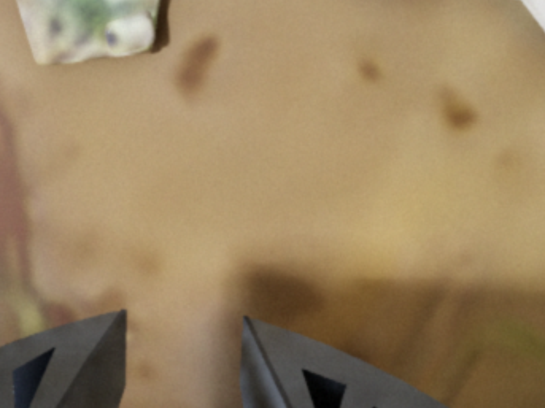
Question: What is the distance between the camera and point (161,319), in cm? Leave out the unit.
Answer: 15

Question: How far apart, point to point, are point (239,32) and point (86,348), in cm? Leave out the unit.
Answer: 6

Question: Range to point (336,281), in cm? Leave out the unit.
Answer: 15

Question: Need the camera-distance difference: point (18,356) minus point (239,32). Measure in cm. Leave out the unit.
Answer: -4

